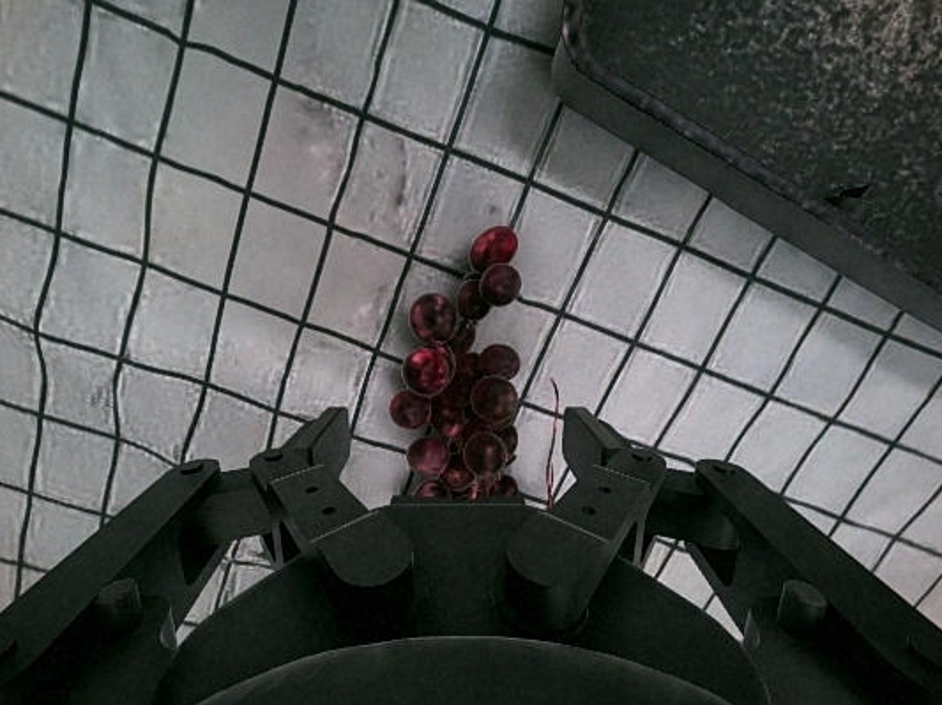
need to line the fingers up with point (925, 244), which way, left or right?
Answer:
right
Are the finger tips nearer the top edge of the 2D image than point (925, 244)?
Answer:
no
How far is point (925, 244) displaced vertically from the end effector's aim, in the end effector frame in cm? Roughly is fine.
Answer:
7 up
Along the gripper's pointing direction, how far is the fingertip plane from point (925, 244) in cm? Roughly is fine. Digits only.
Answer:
3
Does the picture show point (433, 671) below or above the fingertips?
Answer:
below
